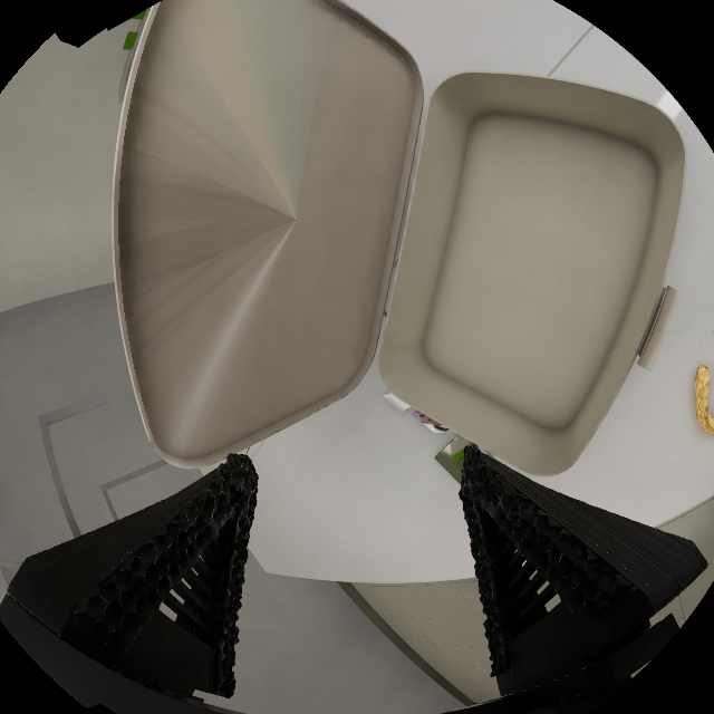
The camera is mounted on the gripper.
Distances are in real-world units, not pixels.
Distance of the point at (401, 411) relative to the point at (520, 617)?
312 millimetres.

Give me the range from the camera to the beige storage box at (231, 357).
165 millimetres.

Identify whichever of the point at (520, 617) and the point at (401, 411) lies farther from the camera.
The point at (401, 411).

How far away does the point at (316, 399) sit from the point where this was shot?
248 millimetres.

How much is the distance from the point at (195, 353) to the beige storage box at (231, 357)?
24 millimetres.

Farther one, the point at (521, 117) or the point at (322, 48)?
The point at (521, 117).

